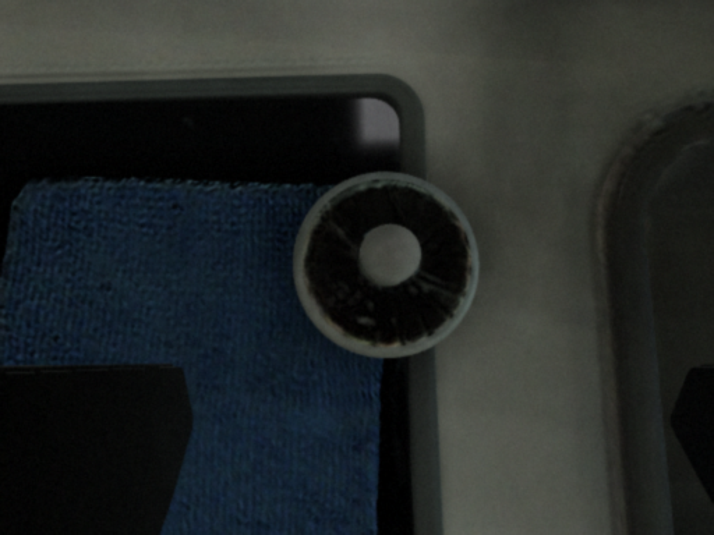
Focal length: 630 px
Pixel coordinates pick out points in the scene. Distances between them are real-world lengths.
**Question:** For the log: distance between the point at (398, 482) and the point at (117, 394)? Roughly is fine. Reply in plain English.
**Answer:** Approximately 0.12 m.

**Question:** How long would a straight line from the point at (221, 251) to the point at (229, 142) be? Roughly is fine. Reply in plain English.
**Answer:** I get 0.03 m.

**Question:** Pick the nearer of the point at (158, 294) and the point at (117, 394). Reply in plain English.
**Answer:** Looks like the point at (117, 394).

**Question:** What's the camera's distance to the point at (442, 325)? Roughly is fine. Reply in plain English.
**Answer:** Somewhere near 0.15 m.

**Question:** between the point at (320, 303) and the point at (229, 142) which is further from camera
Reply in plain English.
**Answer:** The point at (229, 142) lies farther out.

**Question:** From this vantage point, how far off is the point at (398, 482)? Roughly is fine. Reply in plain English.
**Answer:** 0.17 m or so.

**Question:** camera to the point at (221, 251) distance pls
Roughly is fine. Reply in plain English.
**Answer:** The depth is 0.17 m.

